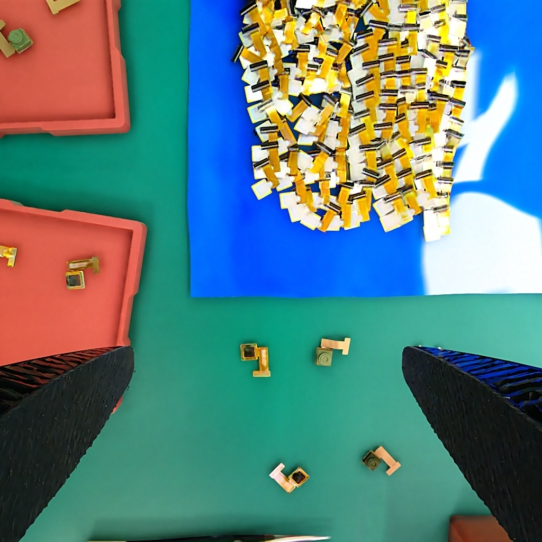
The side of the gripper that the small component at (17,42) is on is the left.
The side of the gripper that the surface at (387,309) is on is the right.
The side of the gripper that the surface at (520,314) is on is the right.
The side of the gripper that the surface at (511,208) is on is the right.
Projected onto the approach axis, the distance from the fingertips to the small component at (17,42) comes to 52 mm.
